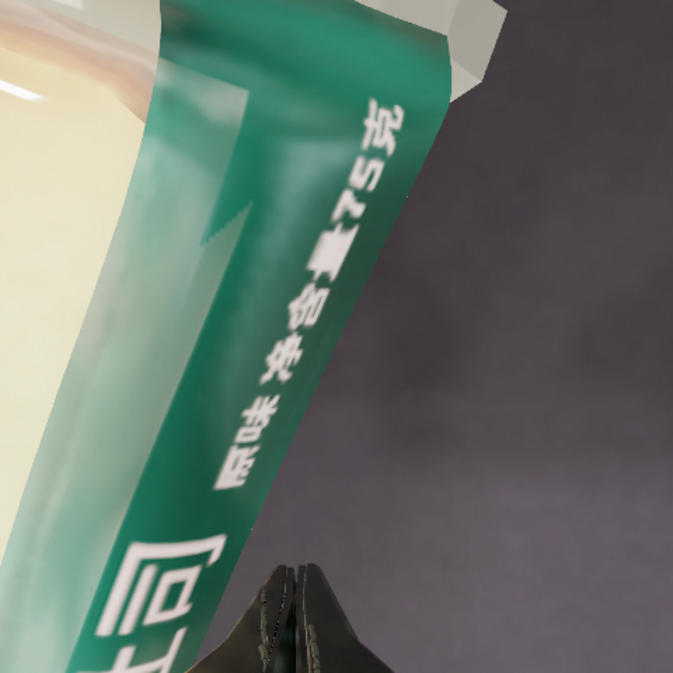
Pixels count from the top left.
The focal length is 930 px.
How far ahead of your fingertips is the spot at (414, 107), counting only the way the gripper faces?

1.4 centimeters.

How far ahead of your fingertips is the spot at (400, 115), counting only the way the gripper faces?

1.0 centimeters.

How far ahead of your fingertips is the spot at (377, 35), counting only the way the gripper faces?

2.6 centimeters.

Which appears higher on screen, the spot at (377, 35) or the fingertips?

The spot at (377, 35).

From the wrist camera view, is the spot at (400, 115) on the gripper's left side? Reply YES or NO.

NO.

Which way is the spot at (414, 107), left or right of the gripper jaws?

Right.

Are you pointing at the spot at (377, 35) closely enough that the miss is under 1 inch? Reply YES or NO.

NO.

